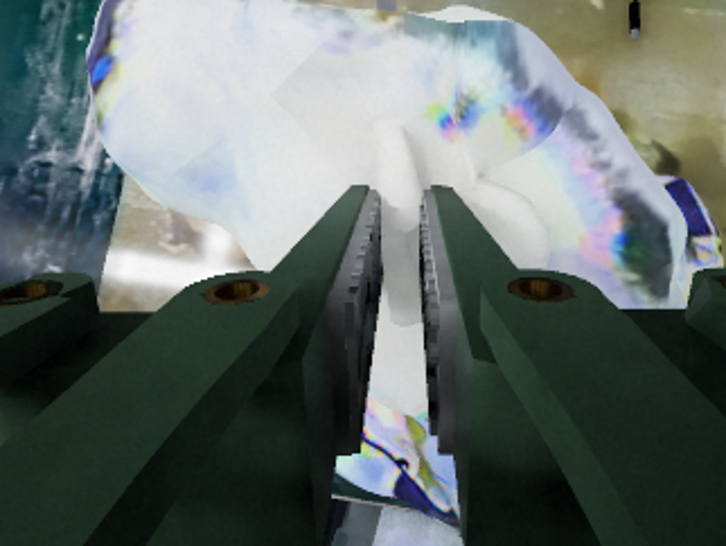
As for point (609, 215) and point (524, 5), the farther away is point (524, 5).
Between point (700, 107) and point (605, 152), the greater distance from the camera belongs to point (700, 107).
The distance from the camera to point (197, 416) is 1.2 inches.
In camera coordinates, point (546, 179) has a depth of 4.1 inches.
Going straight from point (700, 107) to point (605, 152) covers 10.7 inches.
